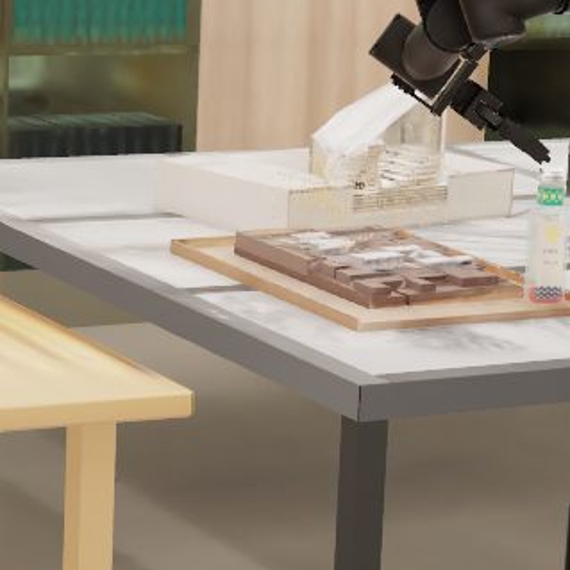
[request] How much jaw opening does the clear bottle at pixel x=553, y=236 require?
[reply] 0.06 m
[request] real length of the clear bottle at pixel x=553, y=236?
[reply] 0.18 m
[request] Quick check: how far is the brown architectural model at pixel x=386, y=258 from the shallow wooden tray at pixel x=220, y=249?
[reply] 0.37 m
